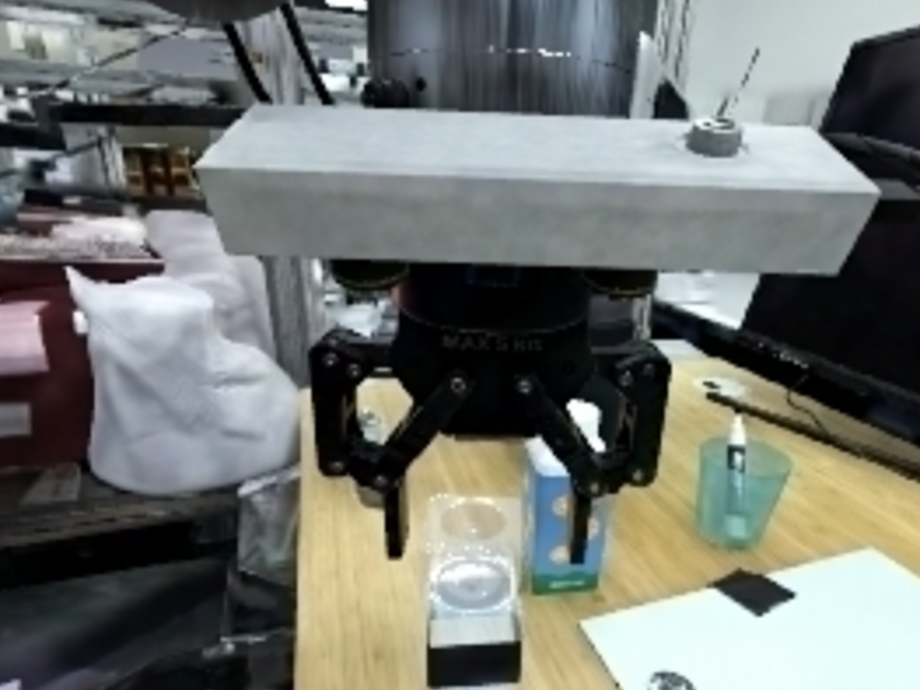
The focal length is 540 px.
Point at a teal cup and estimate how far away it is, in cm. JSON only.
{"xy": [722, 495], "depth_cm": 46.8}
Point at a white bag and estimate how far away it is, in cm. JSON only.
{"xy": [152, 345], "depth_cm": 73.6}
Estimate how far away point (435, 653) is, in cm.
25.4
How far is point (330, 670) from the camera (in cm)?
35.3
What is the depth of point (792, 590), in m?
0.435
